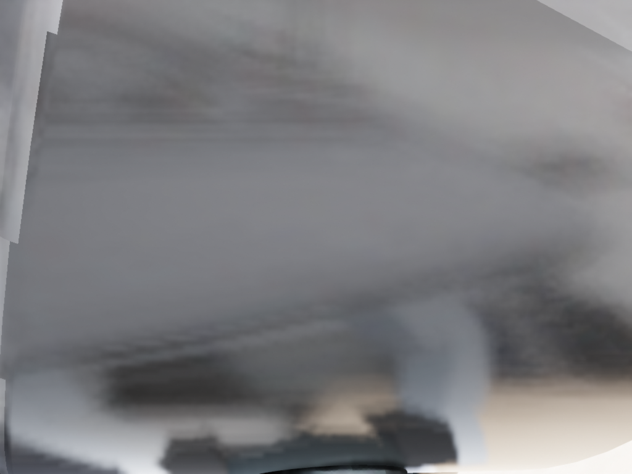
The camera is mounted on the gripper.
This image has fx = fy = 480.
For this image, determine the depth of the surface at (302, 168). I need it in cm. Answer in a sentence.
The surface at (302, 168) appears at a camera distance of 3.3 centimetres.

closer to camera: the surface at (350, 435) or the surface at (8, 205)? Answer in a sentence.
Out of the surface at (350, 435) and the surface at (8, 205), closest to the camera is the surface at (8, 205).

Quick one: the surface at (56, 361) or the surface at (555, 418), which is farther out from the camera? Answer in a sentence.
Comparing how far the surface at (555, 418) and the surface at (56, 361) are from the camera, the farther is the surface at (555, 418).

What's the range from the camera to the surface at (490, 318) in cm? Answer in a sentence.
Relative to the camera, the surface at (490, 318) sits at a depth of 4.6 centimetres.

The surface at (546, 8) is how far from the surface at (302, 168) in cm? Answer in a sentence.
The surface at (546, 8) lies at a distance from the surface at (302, 168) of about 2.2 centimetres.

